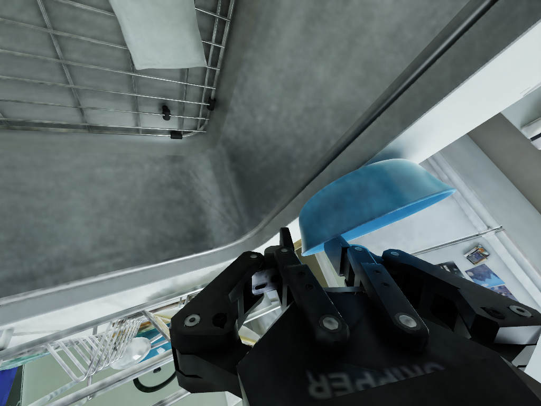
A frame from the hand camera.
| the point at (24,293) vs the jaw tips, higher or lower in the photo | Lower. |
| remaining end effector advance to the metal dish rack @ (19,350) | 5mm. |
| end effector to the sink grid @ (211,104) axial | 181mm. |
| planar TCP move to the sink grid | 114mm to the left, 135mm up. |
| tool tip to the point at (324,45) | 147mm. |
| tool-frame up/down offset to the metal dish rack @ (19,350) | 118mm down. |
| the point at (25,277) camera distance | 210mm. |
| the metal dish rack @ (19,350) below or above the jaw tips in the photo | Below. |
